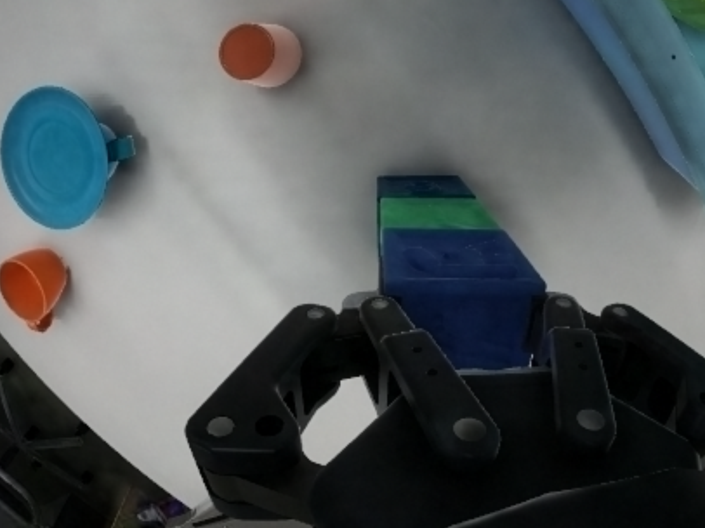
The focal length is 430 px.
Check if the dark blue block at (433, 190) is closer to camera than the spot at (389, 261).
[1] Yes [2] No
[2] No
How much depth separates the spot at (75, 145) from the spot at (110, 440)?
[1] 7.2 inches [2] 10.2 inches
[1] 7.2 inches
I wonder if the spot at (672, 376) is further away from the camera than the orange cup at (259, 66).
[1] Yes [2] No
[2] No
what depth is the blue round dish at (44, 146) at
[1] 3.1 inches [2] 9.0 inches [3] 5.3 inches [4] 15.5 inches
[2] 9.0 inches
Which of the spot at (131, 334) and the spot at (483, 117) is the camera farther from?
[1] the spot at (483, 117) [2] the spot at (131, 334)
[2] the spot at (131, 334)
